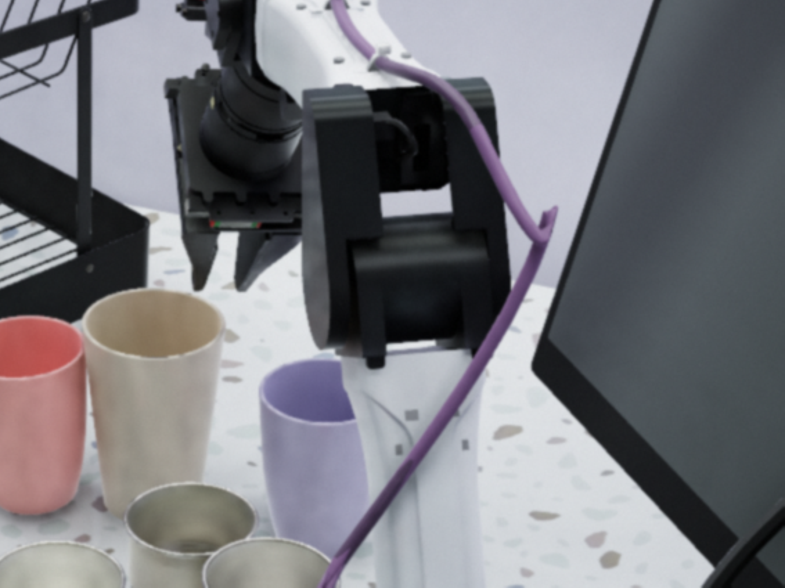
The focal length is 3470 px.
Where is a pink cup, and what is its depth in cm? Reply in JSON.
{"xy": [7, 359], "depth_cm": 216.2}
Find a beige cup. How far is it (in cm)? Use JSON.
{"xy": [152, 368], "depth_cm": 207.2}
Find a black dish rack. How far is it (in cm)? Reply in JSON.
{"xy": [29, 184], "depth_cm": 244.0}
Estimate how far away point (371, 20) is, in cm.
179.1
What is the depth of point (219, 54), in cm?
191.2
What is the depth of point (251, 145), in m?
1.981
